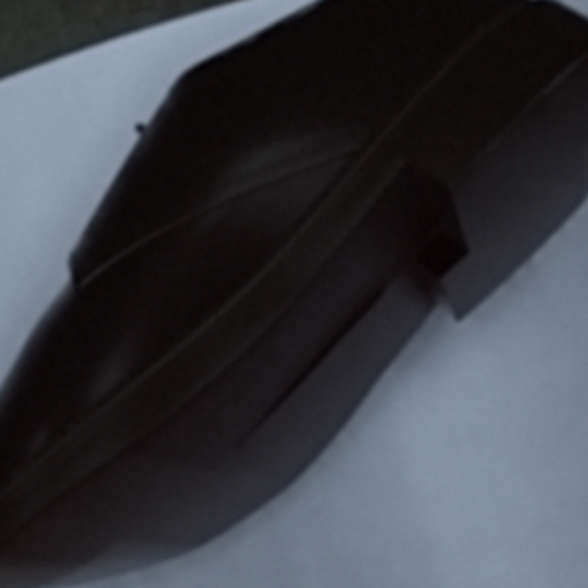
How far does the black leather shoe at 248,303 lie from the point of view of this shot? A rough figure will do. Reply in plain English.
The camera sees the black leather shoe at 248,303 at a depth of 15 cm.
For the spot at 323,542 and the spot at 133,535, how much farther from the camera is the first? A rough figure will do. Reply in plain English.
How much farther the spot at 323,542 is than the spot at 133,535 from the camera: 5 cm.
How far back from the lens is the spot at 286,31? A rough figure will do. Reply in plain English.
Along the camera's viewing axis, the spot at 286,31 is 17 cm out.
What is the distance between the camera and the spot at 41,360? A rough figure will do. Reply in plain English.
The camera depth at the spot at 41,360 is 16 cm.
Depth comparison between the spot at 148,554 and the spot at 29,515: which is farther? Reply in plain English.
Comparing the spot at 148,554 with the spot at 29,515, the object at greater depth is the spot at 148,554.
